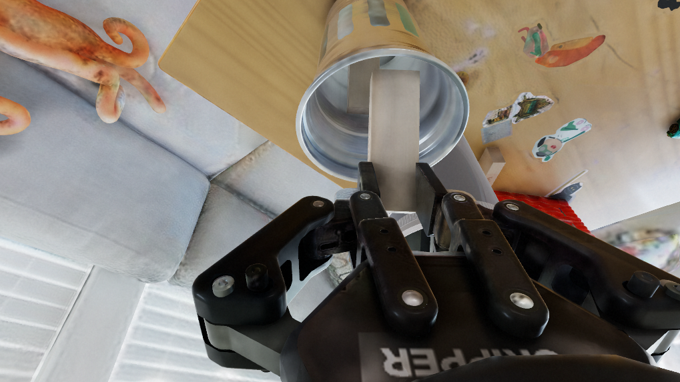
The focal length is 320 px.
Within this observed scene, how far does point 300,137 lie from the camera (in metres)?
0.190

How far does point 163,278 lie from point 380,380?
3.693ft

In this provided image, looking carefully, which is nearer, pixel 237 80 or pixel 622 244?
pixel 237 80

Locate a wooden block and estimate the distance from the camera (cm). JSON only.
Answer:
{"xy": [392, 147], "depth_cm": 16.6}

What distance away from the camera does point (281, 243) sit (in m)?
0.098

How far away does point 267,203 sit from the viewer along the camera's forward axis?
1.340m

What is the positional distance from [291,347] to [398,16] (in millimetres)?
197

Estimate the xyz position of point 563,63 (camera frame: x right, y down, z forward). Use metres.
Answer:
(0.202, -0.115, 0.292)

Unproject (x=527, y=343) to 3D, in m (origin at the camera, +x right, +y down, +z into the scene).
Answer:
(0.041, 0.034, 0.071)

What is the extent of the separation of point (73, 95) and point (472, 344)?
1176 millimetres

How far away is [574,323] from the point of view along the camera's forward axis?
0.077 meters

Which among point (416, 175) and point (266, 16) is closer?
point (416, 175)

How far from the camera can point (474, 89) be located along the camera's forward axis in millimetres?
311

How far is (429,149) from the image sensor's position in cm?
21.6

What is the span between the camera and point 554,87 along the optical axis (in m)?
0.311

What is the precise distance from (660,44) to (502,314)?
353 mm

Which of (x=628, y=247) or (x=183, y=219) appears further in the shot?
(x=628, y=247)

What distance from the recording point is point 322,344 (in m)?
0.069
